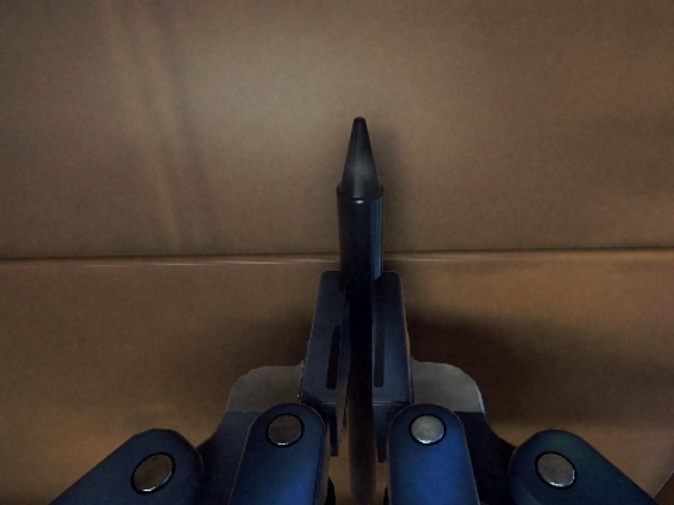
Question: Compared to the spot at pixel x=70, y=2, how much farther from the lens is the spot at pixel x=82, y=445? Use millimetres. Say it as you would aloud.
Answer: Seventy-nine millimetres.

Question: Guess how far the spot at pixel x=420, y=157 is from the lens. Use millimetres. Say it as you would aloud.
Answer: One hundred five millimetres.

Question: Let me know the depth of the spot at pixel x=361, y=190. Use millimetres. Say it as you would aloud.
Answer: Eighty-seven millimetres.

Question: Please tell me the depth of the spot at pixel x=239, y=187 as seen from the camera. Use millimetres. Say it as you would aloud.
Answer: One hundred twelve millimetres.

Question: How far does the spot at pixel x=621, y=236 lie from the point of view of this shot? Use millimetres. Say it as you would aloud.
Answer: One hundred fifteen millimetres.

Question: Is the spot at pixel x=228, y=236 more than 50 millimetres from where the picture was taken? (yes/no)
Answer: Yes.

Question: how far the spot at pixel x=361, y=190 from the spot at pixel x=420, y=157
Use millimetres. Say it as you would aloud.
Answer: Twenty-six millimetres.

